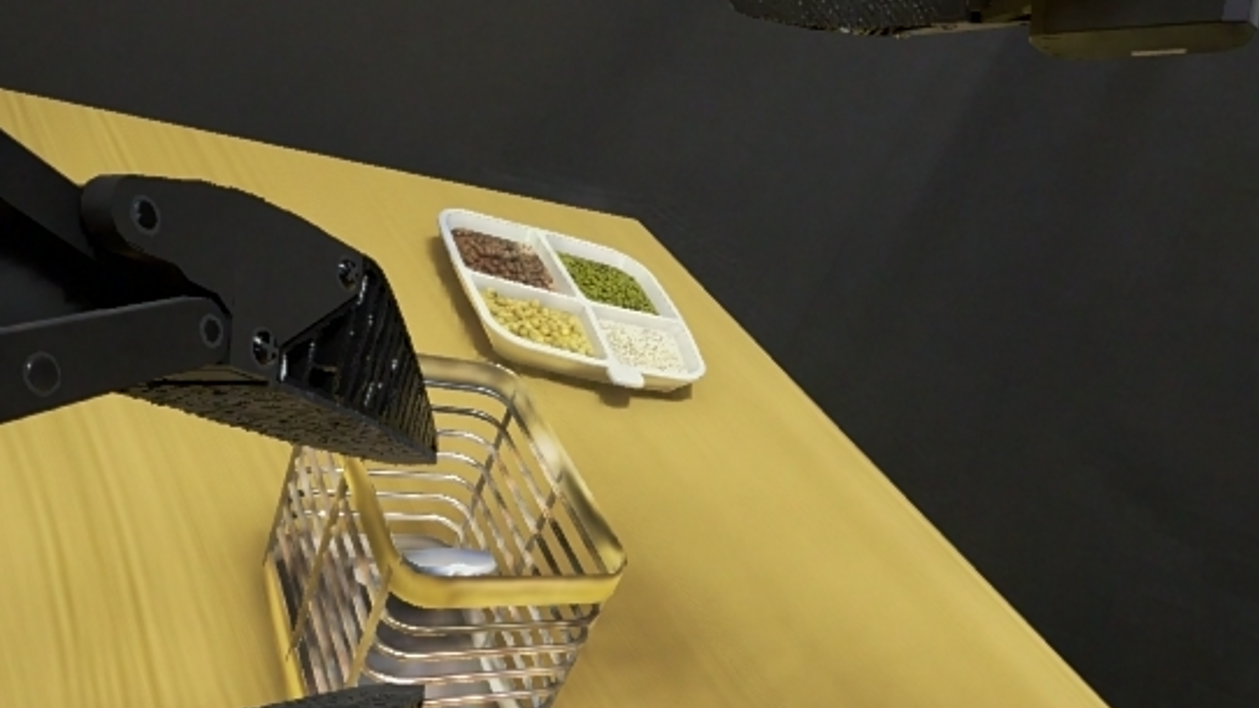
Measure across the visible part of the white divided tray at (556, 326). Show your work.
Actual size ~ 16.3 cm
Edge pixels: (457, 278), (692, 336)
Apparent size = sqrt((692 - 457)**2 + (336 - 278)**2) = 242 px
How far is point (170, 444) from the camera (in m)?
0.386
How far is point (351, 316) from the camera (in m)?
0.148
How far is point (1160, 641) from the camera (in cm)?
112.9
